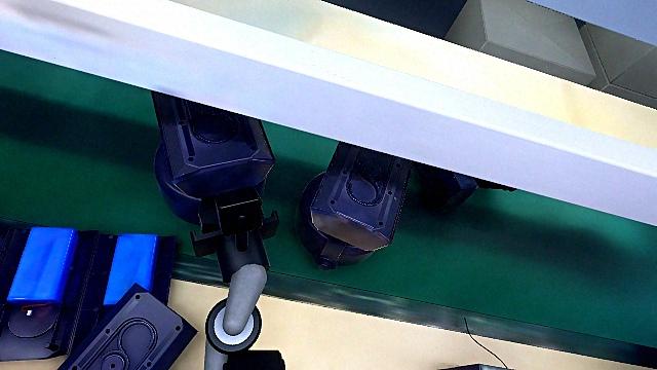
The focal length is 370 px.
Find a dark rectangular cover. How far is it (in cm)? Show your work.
Position in the image: (358, 178)
Edges: (324, 179), (400, 200)
Apparent size = sqrt((400 - 324)^2 + (200 - 179)^2) = 79 px
Real size ≈ 10.7 cm
Distance = focal length * real size / apparent size = 370 * 10.7 / 79 = 50.1 cm
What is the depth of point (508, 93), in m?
1.000
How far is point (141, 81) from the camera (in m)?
0.262
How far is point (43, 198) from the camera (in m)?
0.561
